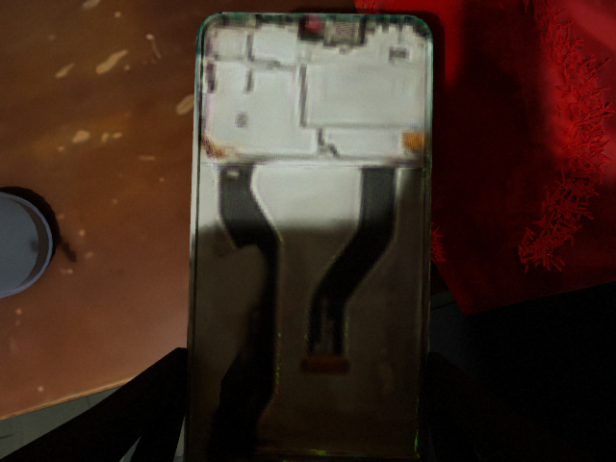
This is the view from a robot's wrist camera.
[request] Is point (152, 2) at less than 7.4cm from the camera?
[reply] No
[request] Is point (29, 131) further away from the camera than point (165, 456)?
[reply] Yes
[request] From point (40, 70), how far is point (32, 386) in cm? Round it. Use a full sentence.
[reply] Going straight from point (40, 70) to point (32, 386) covers 15cm.
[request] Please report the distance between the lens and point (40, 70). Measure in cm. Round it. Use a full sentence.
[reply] Point (40, 70) sits 17cm from the camera.
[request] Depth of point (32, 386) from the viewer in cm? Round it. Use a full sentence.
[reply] The depth of point (32, 386) is 17cm.
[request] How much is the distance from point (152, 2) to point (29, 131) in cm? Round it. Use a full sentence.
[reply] The distance separating point (152, 2) and point (29, 131) is roughly 9cm.
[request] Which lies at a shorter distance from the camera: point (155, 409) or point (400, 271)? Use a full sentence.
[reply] Of point (155, 409) and point (400, 271), the one in front from the camera's view is point (155, 409).
